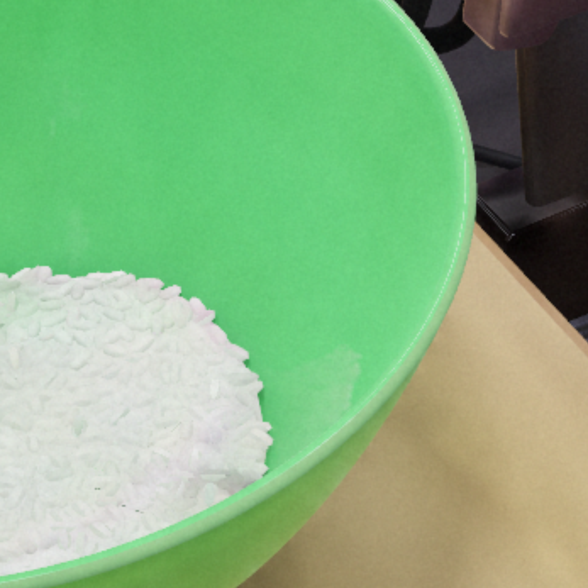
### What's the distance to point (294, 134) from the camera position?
Around 0.457 m.

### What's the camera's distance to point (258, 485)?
Around 0.364 m.

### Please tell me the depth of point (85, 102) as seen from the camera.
Around 0.477 m.

